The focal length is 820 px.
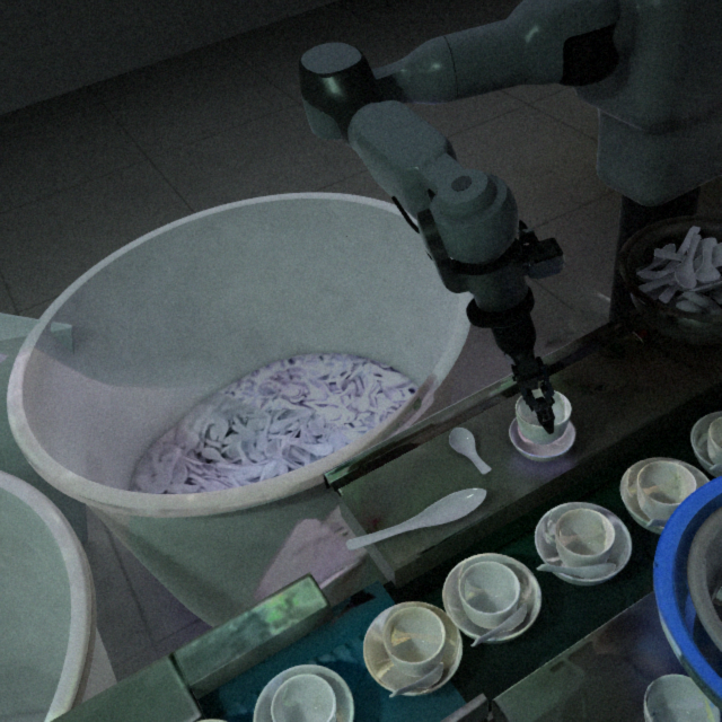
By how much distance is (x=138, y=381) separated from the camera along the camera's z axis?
6.681ft

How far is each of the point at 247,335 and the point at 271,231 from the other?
0.309 metres

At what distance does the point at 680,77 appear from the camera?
1149 millimetres

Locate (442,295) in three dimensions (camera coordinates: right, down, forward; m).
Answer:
(0.185, -0.149, 1.846)

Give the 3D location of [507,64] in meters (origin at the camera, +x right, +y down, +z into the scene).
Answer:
(0.196, -0.398, 1.095)

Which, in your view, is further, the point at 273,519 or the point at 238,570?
the point at 238,570

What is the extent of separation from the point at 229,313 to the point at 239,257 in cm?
15.9

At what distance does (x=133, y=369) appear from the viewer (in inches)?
79.43

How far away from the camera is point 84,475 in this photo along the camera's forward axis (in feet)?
5.752

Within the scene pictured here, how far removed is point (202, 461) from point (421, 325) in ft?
2.126

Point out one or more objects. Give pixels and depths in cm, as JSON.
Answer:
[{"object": "cup", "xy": [485, 609], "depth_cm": 98.4}]

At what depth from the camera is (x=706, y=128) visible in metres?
1.273

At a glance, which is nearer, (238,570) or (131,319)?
(238,570)

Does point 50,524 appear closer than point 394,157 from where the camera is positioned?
No

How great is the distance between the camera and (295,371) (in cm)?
224.0

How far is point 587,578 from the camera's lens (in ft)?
3.172

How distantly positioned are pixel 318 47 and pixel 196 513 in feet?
2.482

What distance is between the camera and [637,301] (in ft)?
3.984
